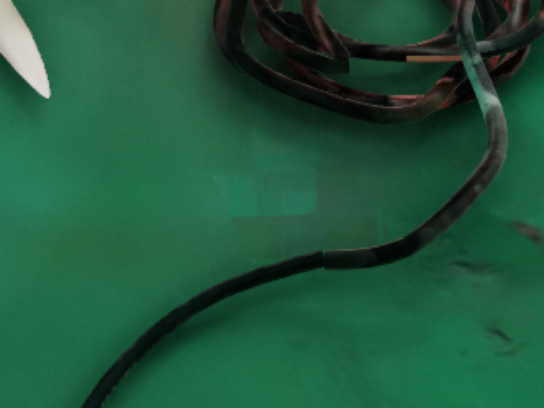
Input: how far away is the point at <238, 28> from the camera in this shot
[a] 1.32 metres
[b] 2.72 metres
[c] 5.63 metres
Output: [a]
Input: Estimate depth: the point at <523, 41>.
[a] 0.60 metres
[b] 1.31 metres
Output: [b]
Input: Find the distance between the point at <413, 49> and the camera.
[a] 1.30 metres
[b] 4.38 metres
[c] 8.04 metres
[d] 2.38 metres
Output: [a]
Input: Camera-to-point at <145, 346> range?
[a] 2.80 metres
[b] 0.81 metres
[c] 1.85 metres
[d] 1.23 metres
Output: [d]
